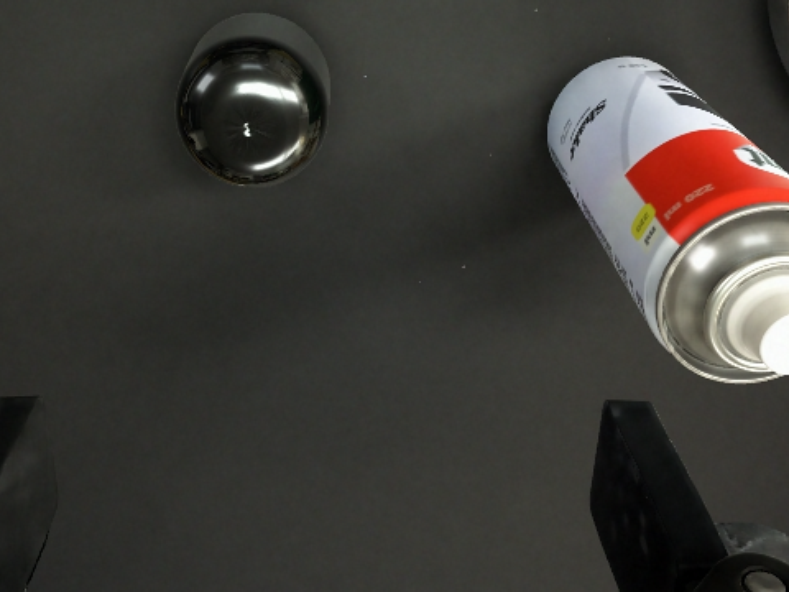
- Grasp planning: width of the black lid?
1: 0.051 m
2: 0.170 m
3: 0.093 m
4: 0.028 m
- 1
